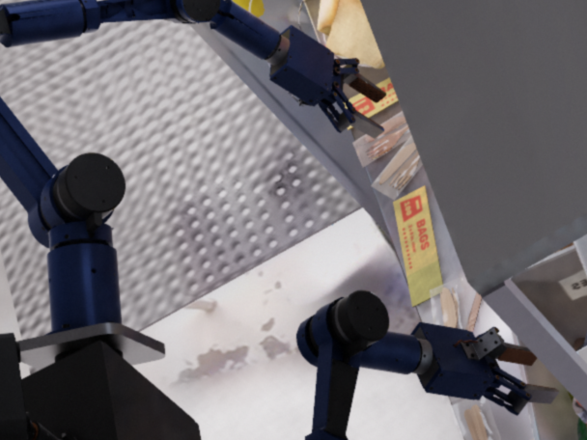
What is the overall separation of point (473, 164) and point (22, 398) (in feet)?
2.516

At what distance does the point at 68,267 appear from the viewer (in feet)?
12.473

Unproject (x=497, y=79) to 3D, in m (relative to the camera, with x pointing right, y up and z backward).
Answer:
(0.210, 0.145, -2.972)

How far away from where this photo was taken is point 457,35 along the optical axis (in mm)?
3032

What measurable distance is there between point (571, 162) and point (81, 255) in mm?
1092

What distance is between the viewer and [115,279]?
12.543 feet

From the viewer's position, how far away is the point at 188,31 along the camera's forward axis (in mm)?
5911

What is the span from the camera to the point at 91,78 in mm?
5986

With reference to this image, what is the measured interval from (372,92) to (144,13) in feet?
1.213

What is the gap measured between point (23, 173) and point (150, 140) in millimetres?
1902

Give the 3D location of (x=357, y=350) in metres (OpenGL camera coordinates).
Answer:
(0.074, -0.150, -3.310)

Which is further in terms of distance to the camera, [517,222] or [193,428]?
[193,428]

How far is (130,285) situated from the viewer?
5631mm

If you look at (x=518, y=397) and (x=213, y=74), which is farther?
(x=213, y=74)

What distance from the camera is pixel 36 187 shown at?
3910 millimetres

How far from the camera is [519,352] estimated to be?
3573 millimetres

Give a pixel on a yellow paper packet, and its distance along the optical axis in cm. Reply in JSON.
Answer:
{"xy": [416, 237], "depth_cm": 410.9}

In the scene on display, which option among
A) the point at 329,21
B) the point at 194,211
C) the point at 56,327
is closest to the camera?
the point at 56,327
